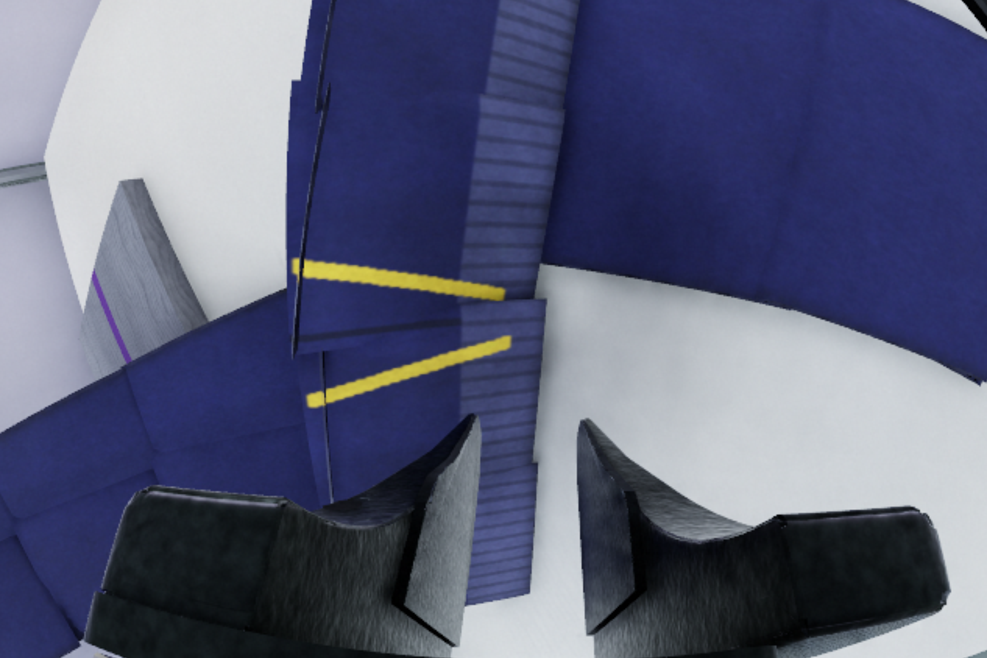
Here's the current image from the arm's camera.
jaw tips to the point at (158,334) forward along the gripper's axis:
4.1 inches
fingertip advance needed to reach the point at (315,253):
1.0 inches
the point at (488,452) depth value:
7.6 inches
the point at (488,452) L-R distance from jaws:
0.6 inches left
